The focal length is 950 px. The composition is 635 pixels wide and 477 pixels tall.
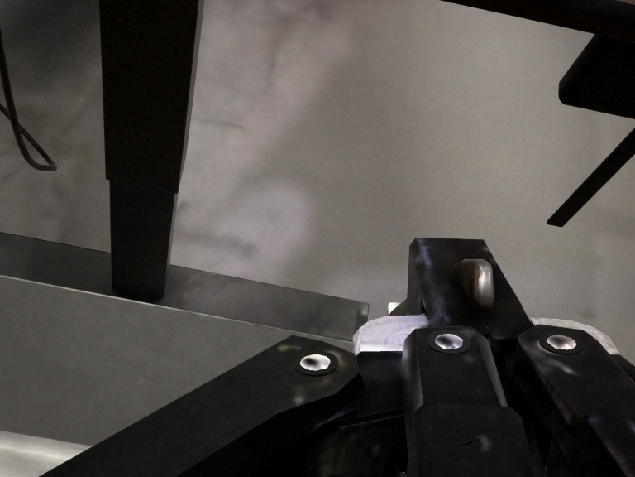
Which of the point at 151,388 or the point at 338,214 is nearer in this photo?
the point at 151,388

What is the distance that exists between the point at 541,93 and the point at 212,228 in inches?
22.83

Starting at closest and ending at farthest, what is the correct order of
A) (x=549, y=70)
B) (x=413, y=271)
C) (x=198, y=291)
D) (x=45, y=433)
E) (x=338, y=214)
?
(x=413, y=271), (x=45, y=433), (x=198, y=291), (x=338, y=214), (x=549, y=70)

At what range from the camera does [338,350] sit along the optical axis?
0.404ft

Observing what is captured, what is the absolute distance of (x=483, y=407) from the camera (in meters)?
0.10

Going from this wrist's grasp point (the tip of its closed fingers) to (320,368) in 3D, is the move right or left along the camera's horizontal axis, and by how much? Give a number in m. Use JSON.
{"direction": "left", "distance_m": 0.022}

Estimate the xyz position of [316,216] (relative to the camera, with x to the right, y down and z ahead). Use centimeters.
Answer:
(-0.2, -3.1, 134.8)

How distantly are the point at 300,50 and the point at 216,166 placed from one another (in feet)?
0.81

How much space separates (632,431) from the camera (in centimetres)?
10.1

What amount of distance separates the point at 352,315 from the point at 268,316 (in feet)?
0.36

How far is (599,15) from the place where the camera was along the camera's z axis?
0.46 metres

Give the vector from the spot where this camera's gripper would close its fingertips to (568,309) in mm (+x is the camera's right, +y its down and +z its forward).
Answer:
(335, 92, 1186)

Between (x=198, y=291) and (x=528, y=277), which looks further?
(x=528, y=277)

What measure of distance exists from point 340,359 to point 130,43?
0.64 metres

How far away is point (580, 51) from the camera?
1561 mm

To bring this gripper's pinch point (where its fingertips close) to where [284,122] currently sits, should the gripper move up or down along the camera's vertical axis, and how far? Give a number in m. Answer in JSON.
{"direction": "up", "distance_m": 0.179}

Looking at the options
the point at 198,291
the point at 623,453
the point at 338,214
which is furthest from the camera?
the point at 338,214

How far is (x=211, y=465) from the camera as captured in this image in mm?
102

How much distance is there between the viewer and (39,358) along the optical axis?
13.46 inches

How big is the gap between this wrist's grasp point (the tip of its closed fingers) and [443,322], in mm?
35

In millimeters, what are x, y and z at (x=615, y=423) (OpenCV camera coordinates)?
(32, 20, 102)

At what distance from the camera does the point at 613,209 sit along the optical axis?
4.735 ft

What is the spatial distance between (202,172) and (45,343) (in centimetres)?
101.0

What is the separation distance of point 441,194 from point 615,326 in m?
0.31

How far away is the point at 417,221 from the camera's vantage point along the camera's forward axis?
54.09 inches

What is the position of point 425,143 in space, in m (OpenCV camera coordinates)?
(0.162, -0.142, 1.432)

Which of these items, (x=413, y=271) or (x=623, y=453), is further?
(x=413, y=271)
